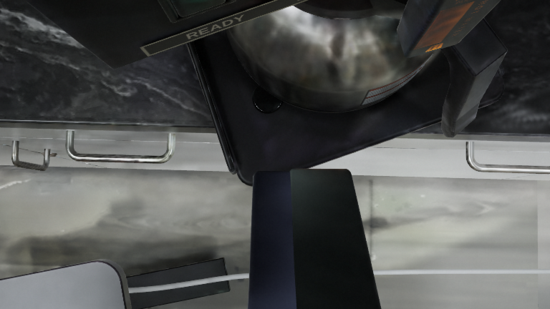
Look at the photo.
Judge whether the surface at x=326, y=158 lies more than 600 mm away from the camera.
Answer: nope
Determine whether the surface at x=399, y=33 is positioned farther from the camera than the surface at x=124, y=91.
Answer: nope
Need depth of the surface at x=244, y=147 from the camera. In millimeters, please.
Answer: 473
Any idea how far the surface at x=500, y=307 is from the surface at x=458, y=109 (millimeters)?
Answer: 1075
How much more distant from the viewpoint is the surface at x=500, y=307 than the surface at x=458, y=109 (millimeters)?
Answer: 947
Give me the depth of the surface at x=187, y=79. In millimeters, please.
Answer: 497
